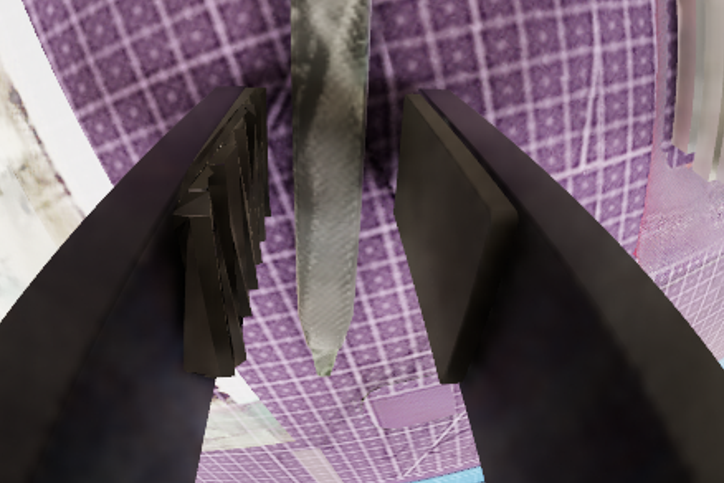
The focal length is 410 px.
I'm teleoperating. How do I nudge the gripper in its own frame to get to the surface at (617, 126)? Tell me briefly.
Move the gripper 7.2 cm right, 0.8 cm up and 0.5 cm forward.
hmm, the surface at (440, 53)... left of my hand or right? Tell me briefly.
The answer is right.
In the image from the wrist camera, what shift lines the gripper up on the surface at (668, 105)? Tell me briefly.
Approximately 9.0 cm right and 1.6 cm up.
How far must the end effector move forward until its tips are level with the surface at (668, 105)? Tell me briefly.
The surface at (668, 105) is 0.5 cm ahead.
What's the forward offset of the surface at (440, 53) from the fingertips along the tool axis? Tell me briefly.
Approx. 0.5 cm.
